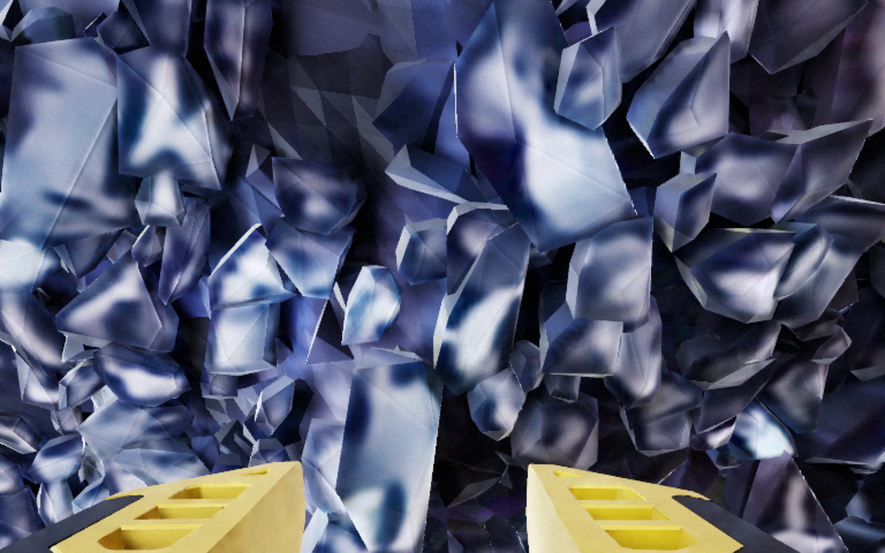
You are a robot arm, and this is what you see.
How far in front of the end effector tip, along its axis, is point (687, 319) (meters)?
0.025 meters or so.
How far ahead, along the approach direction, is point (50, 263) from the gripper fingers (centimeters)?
Point (50, 263): 6.3 centimeters.
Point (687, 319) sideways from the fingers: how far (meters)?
Should be 0.063 meters to the right.
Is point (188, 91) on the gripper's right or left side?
I'd say left.
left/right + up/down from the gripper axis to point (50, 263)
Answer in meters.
Go 0.108 meters to the left and 0.034 meters up.
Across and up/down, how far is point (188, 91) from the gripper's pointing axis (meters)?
The sideways and vertical offset from the gripper's axis to point (188, 91) is 0.052 meters to the left and 0.082 meters up.
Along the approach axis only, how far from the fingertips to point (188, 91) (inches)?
I'd say 1.4 inches.
